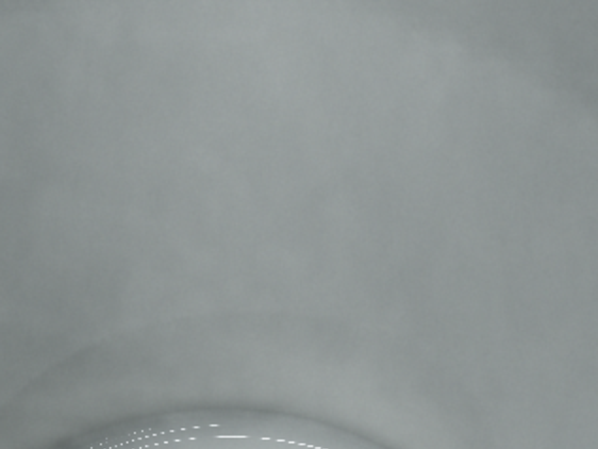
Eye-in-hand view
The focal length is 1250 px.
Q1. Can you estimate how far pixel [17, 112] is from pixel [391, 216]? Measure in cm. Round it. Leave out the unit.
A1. 3

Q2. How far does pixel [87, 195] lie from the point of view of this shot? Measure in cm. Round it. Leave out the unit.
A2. 11

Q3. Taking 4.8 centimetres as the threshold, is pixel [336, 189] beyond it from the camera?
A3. Yep.

